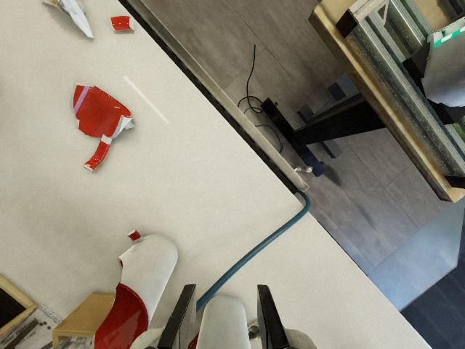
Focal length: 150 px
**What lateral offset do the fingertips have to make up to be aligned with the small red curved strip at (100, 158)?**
Left by 208 millimetres

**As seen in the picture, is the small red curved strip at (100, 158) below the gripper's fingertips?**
No

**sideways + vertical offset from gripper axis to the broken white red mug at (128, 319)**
Left by 127 millimetres, then down by 99 millimetres

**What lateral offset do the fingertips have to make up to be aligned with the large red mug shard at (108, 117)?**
Left by 193 millimetres

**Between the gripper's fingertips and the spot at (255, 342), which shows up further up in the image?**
The gripper's fingertips

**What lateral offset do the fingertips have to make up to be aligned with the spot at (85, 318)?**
Left by 216 millimetres

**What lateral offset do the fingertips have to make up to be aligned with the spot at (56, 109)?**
Left by 280 millimetres

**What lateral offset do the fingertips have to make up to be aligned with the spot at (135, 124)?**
Left by 155 millimetres

